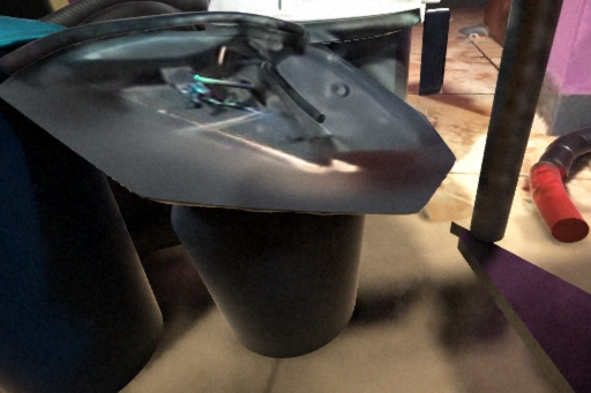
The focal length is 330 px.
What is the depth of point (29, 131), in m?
0.196
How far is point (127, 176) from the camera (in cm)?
18.1
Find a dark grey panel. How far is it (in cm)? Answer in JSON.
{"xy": [208, 108], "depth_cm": 25.3}
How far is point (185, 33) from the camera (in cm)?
27.1
